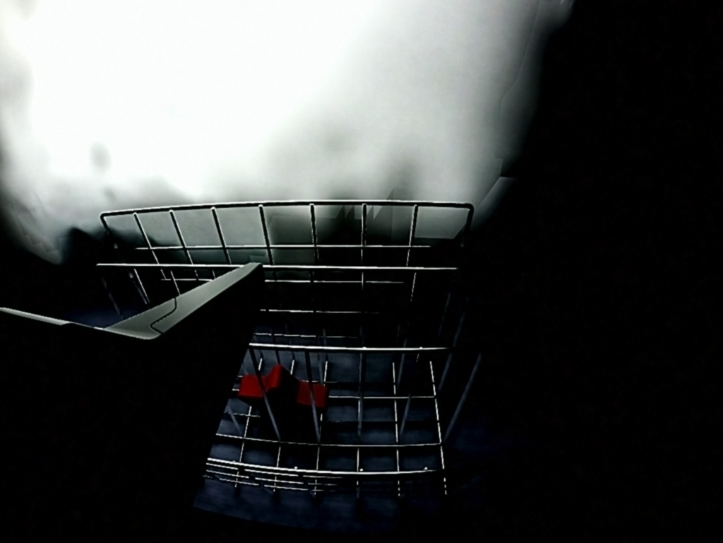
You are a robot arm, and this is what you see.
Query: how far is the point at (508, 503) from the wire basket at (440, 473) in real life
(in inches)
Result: 4.9 inches
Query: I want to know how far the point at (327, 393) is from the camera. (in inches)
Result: 8.6 inches
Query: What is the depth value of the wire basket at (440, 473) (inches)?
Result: 5.0 inches
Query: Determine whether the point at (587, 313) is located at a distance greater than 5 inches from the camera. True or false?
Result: false
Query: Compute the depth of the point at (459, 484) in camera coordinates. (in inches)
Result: 8.2 inches
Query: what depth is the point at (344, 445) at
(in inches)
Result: 8.9 inches
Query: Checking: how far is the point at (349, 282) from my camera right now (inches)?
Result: 8.6 inches
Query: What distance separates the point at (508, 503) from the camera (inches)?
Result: 7.6 inches
